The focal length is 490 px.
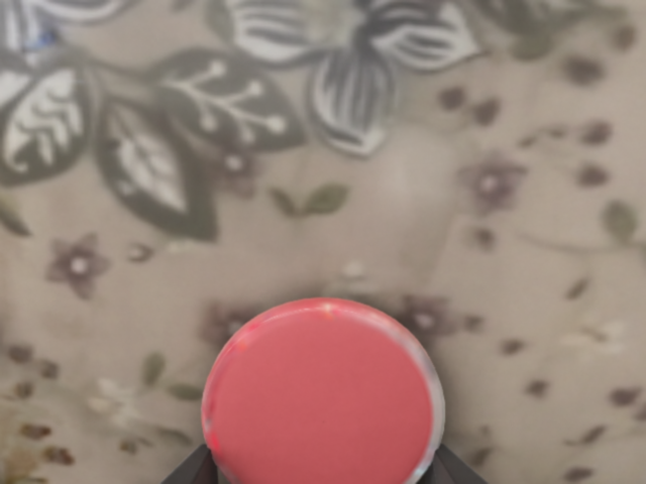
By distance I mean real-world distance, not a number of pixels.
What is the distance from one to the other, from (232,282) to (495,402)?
0.061m

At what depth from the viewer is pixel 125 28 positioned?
0.284 feet

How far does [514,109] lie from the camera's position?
0.090 metres

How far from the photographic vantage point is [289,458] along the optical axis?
0.096 m

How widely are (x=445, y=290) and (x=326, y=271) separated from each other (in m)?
0.024

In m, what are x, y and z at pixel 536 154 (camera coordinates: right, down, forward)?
(0.040, -0.017, 0.092)

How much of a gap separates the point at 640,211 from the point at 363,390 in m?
0.064

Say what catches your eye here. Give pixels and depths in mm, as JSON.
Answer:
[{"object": "red round container", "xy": [360, 402], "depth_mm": 93}]

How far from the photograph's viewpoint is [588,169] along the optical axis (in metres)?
0.093

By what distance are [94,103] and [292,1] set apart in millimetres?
40

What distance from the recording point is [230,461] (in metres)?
0.096

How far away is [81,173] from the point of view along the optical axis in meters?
0.092

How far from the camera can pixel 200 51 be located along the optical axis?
0.088 metres

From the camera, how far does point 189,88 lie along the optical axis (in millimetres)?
89

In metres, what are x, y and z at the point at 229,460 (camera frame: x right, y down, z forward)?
(-0.018, 0.043, 0.096)
